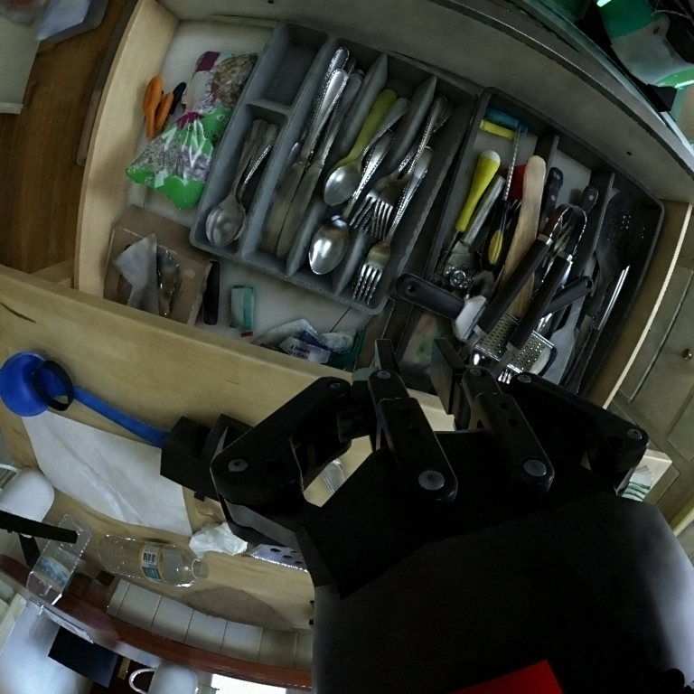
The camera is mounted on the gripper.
(1) Compute the depth of the fork @ (372, 192) in camera coordinates. I need it in millimeters. Number only.
Solution: 380
(2) Would you say the metal spoon @ (255, 163) sits under 890 mm away from the camera?
Solution: Yep.
(3) How do the flat brown paper @ (259, 615) and the plastic bag @ (177, 176) compare, which is closer to the camera?
Solution: plastic bag
(4) What's the depth to the point at (57, 332) in millimeters? Number only.
Solution: 273
(5) depth check: the point at (295, 14) vs the white paper sheet @ (76, 464), which is farther
Solution: white paper sheet @ (76, 464)
(6) How far away does the crumpled white tissue @ (223, 543) sit from the point where this was shot in millimeters? Number only.
Solution: 350
(7) does the point at (596, 117) exceed 500 mm in distance from the camera
Solution: Nope.
